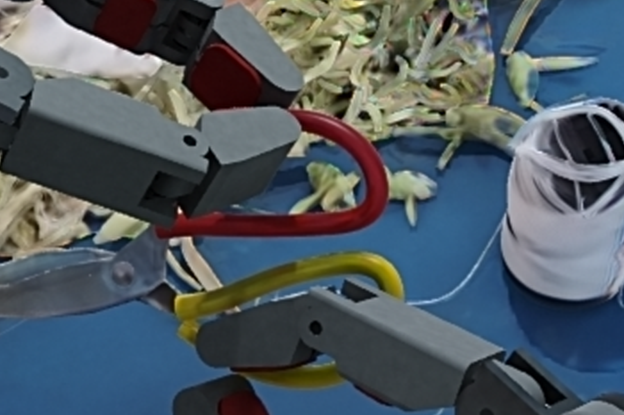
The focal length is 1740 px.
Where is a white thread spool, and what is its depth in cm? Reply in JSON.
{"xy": [583, 189], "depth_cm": 88.2}
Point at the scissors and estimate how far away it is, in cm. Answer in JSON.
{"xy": [15, 282], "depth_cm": 77.2}
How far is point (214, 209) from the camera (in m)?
0.701
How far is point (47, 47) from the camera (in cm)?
101.7
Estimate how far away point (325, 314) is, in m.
0.674
